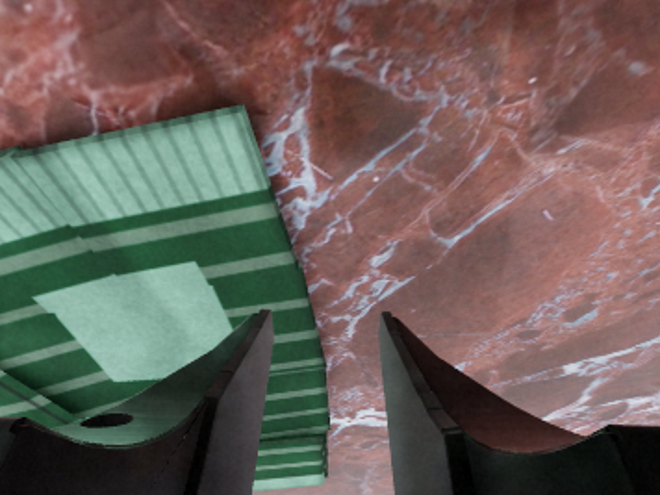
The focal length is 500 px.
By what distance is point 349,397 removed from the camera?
30.3 centimetres

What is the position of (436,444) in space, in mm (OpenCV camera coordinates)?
(16, 29, 75)

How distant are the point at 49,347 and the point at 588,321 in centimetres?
26.0

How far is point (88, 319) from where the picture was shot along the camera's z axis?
209 millimetres

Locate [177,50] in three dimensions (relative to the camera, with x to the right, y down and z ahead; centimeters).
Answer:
(-4.2, -5.4, 13.4)

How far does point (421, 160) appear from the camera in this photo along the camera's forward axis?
0.171 m

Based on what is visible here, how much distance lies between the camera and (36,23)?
0.126 m

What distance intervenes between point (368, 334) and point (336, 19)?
0.160m

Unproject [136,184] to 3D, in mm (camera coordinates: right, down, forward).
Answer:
(-64, -21, 161)

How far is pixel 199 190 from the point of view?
0.166 metres

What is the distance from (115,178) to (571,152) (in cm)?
15.5

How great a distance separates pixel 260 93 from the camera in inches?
5.77

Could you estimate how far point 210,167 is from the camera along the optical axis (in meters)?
0.159

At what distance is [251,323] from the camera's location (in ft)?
0.428

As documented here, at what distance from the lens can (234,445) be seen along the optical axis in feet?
0.329
